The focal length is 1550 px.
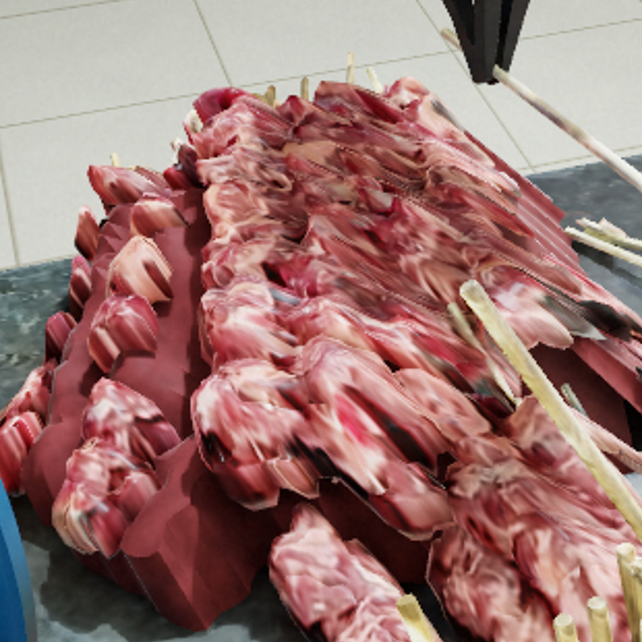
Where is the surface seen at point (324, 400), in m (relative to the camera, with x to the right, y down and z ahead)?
(0.001, 0.029, 0.584)

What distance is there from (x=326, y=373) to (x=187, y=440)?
69 mm

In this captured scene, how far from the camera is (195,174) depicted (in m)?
0.707

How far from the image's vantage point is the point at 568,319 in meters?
0.624

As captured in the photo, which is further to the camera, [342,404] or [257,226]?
[257,226]

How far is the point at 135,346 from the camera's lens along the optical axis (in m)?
0.646

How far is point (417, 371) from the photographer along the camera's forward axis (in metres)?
0.597

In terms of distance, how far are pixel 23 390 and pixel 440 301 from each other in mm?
180

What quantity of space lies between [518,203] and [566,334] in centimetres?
13.5

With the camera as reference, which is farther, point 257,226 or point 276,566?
point 257,226

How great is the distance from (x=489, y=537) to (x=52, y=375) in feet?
0.688

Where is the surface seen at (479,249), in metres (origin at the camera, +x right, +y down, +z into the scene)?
(0.066, -0.029, 0.639)

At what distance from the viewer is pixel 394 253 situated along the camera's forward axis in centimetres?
64.2

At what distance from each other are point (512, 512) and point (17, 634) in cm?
28.3

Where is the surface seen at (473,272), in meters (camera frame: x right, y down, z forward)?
(0.063, -0.020, 0.639)

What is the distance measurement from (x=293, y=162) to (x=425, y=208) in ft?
0.207

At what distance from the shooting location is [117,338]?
64.6 centimetres

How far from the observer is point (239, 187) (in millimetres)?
659

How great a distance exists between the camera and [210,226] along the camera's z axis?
2.267 feet

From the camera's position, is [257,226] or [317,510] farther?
[257,226]

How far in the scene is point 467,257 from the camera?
2.099 feet
